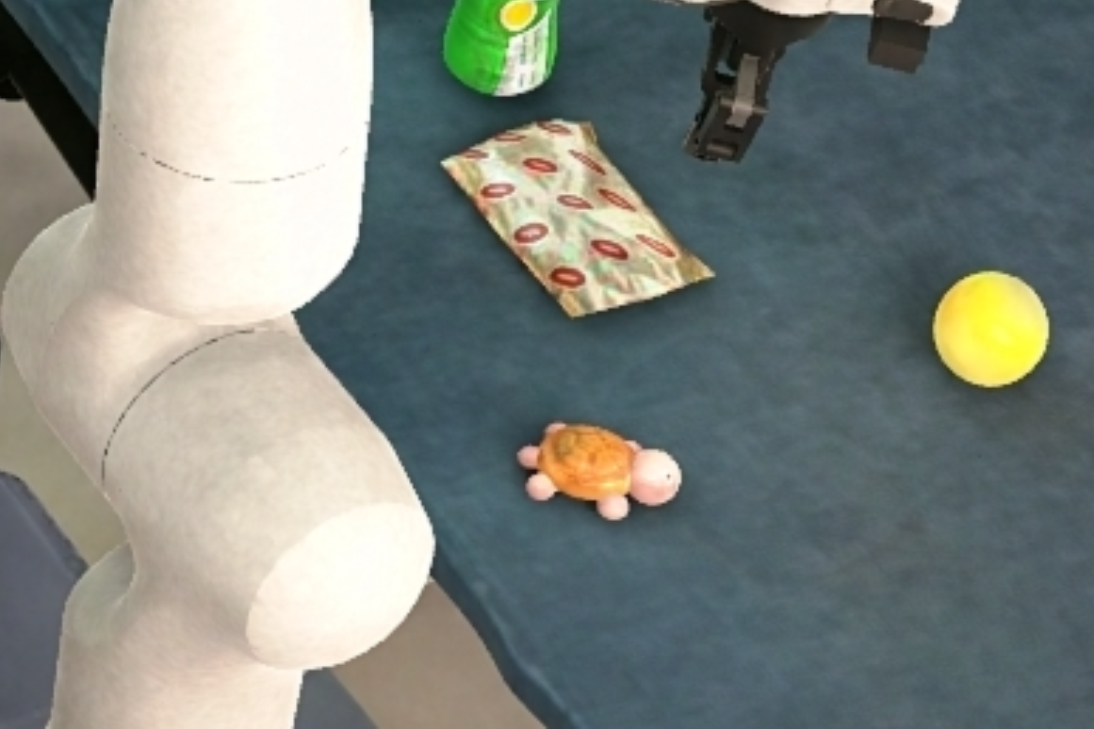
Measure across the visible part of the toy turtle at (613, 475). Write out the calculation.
Real size ≈ 8.7 cm
Opposite edges: (520, 450), (675, 492)
Size in the image = √((675 - 520)² + (492 - 450)²) = 161 px
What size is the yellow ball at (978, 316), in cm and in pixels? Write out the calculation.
Real size ≈ 6.4 cm
Opposite edges: (950, 288), (1031, 370)
Size in the image = √((1031 - 950)² + (370 - 288)²) = 115 px
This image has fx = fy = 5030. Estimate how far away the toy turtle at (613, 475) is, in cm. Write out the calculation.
Distance from the camera = focal length · real size / size in the image = 5030 · 8.7 / 161 = 271.8 cm
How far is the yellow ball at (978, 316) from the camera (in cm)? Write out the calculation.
Distance from the camera = focal length · real size / size in the image = 5030 · 6.4 / 115 = 279.9 cm
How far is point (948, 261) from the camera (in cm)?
290.7
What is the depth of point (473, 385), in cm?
275.7
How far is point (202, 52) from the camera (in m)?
1.99
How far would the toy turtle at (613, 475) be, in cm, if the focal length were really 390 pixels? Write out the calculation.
Distance from the camera = focal length · real size / size in the image = 390 · 8.7 / 161 = 21.1 cm
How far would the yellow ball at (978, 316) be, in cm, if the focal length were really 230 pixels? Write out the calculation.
Distance from the camera = focal length · real size / size in the image = 230 · 6.4 / 115 = 12.8 cm
